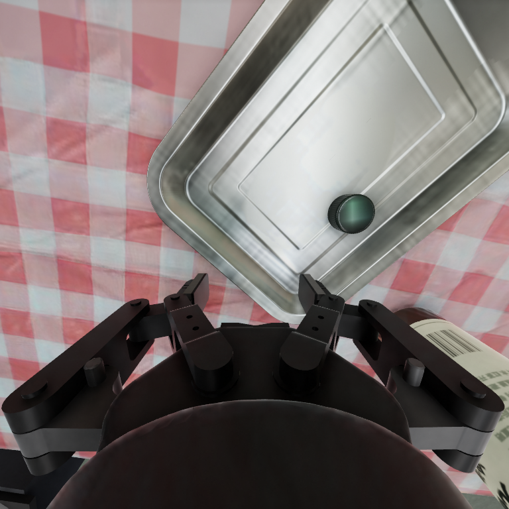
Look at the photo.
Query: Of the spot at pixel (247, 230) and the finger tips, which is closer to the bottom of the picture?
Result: The finger tips are nearer the bottom of the picture than the spot at pixel (247, 230).
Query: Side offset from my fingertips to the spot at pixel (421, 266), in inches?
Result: Measured sideways from the fingers, the position of the spot at pixel (421, 266) is 6.0 inches right.
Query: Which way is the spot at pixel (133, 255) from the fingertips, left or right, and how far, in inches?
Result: Measured sideways from the fingers, the position of the spot at pixel (133, 255) is 4.3 inches left.
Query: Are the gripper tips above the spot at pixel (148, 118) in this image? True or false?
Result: False.
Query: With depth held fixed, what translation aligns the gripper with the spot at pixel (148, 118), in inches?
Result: Pointing the fingers straight at the spot at pixel (148, 118) calls for a shift of 3.1 inches left and 4.9 inches up.
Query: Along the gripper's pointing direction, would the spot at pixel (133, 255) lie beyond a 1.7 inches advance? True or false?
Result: false
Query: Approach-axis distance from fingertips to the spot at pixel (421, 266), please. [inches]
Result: In the gripper's forward direction, the gap from the tips to the spot at pixel (421, 266) measures 0.9 inches.
